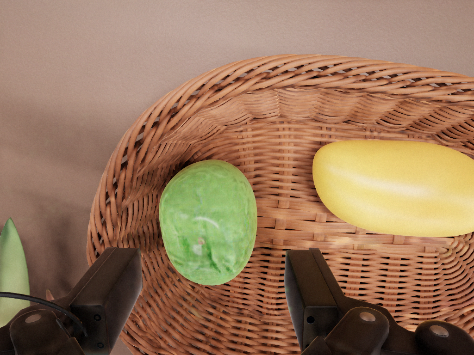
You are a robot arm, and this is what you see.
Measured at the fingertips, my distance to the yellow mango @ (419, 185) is 130 mm.
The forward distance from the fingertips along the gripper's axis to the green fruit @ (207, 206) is 27 mm.
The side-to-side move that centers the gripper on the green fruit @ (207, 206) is 6 mm left.
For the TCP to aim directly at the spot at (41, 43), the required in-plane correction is 132 mm left and 117 mm up.
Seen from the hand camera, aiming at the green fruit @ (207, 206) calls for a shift up.
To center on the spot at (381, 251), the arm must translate right.
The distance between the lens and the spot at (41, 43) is 256 mm.
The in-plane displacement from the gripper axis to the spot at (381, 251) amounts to 124 mm right and 40 mm down.
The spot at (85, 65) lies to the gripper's left.
